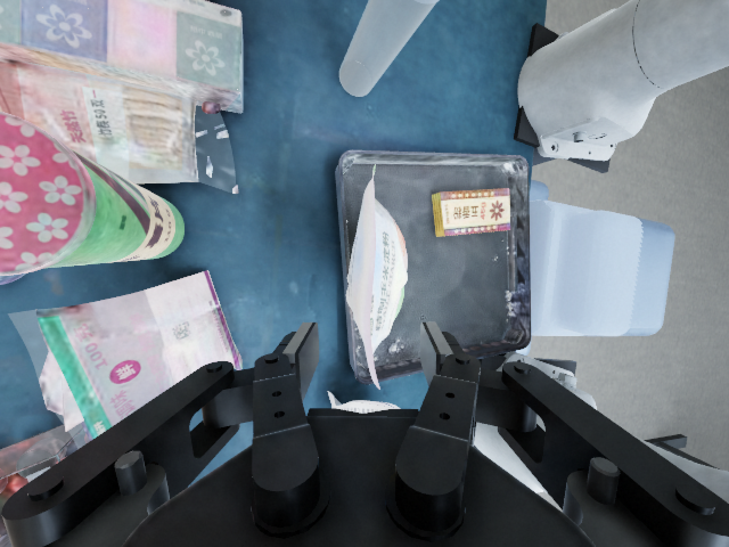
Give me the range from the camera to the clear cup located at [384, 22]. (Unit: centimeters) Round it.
~26 cm.
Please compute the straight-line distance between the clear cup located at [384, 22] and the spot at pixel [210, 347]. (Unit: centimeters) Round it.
~34 cm.
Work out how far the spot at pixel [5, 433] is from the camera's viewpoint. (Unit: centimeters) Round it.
~29 cm.
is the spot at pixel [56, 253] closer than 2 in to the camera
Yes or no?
No.
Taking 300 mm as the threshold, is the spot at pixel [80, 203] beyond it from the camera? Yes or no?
No.
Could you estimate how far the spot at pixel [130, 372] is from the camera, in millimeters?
~238 mm.
